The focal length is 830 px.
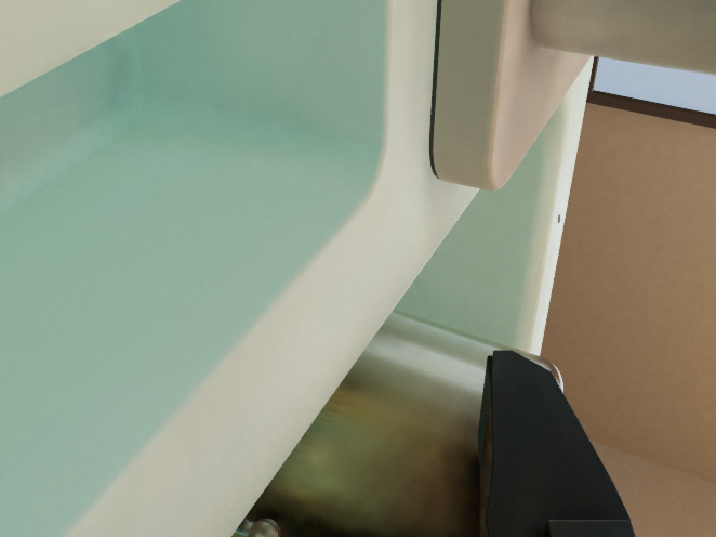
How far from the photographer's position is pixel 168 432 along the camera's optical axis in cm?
7.2

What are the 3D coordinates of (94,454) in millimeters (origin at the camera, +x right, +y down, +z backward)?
(-22, 15, -68)

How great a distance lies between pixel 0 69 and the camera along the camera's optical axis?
0.045 meters

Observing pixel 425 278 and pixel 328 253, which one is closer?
pixel 328 253

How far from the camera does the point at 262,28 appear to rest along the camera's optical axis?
9.8 centimetres

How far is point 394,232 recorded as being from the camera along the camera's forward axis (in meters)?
0.111

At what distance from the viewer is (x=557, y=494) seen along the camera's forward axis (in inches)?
4.78

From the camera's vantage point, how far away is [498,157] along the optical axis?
0.114m

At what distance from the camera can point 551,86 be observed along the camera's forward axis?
133mm

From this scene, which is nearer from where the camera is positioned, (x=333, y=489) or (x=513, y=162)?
(x=513, y=162)

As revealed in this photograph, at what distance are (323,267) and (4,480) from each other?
3.9 cm

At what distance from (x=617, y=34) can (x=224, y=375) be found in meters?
0.066

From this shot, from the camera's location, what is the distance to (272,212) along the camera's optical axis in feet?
0.314

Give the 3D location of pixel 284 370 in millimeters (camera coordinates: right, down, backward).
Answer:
(-8, 11, -91)

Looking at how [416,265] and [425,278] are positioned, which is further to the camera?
[425,278]

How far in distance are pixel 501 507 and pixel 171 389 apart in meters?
0.064
